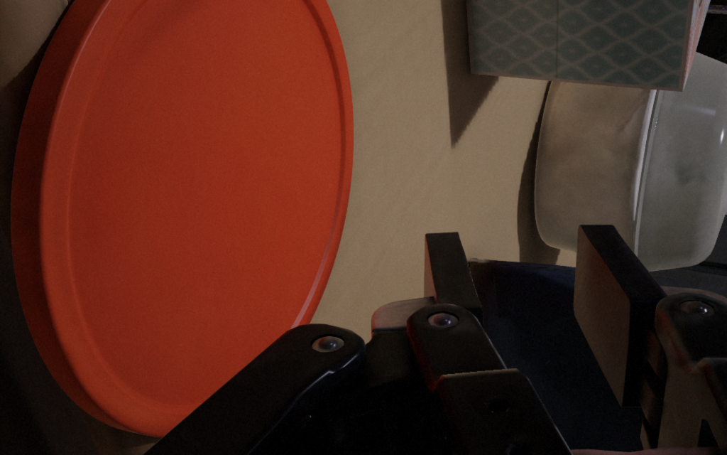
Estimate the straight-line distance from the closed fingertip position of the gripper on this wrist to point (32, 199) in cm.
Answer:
10.9

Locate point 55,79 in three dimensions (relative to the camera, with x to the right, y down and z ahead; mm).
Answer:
(-70, -34, 177)

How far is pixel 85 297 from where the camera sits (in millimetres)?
194

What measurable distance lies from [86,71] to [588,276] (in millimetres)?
121

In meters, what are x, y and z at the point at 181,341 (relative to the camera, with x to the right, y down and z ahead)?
(-0.055, 0.034, 0.233)

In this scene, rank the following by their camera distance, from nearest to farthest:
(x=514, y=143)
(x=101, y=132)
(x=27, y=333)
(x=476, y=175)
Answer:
(x=101, y=132)
(x=27, y=333)
(x=476, y=175)
(x=514, y=143)

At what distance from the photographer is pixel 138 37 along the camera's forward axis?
0.196 metres

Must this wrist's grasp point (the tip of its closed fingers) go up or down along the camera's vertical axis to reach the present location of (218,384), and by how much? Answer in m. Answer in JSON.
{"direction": "down", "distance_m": 0.043}

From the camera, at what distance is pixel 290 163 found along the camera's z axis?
0.895 ft

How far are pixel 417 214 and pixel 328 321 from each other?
101 millimetres

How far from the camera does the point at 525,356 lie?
497 mm

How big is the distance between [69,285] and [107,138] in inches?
1.46

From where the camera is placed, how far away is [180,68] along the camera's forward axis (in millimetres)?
212

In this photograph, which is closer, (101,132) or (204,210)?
(101,132)

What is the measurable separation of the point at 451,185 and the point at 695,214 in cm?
24.4

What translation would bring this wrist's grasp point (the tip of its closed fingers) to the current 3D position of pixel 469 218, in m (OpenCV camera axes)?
(0.036, -0.015, 0.336)

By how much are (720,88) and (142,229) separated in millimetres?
528

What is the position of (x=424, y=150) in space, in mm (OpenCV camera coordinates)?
(32, -41, 412)

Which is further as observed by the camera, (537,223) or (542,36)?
(537,223)

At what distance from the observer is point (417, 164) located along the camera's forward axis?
1.331 feet

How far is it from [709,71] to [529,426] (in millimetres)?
601

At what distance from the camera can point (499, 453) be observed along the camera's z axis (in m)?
0.085

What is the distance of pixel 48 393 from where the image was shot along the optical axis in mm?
280

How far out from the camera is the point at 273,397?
0.342 ft

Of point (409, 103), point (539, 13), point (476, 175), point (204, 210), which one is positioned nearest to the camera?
point (204, 210)

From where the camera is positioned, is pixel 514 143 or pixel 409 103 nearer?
pixel 409 103

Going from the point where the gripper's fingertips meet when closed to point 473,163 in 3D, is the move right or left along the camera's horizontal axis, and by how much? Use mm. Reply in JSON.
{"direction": "right", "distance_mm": 37}
